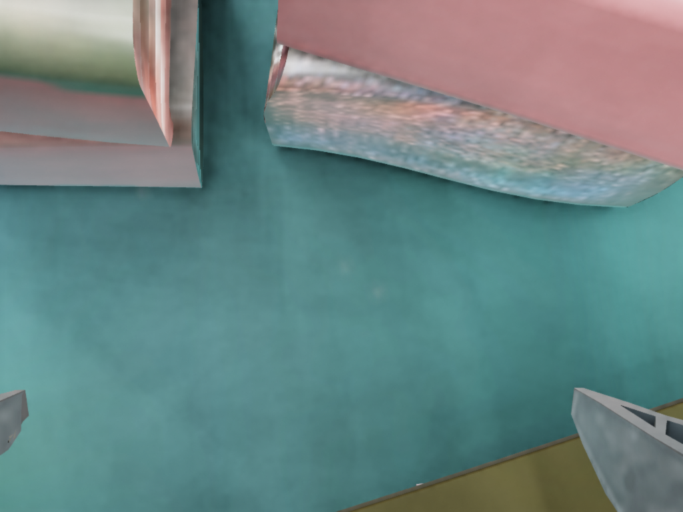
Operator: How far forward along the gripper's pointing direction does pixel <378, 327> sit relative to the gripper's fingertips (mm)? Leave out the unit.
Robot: 143
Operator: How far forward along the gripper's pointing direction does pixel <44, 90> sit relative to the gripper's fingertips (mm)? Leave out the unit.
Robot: 41
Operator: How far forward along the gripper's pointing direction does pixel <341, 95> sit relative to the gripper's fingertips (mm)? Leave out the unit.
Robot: 106
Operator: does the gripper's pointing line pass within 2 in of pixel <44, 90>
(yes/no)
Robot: no
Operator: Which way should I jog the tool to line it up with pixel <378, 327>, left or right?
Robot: right
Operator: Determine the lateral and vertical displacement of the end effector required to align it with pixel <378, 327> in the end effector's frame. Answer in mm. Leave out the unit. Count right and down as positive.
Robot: [19, 48]
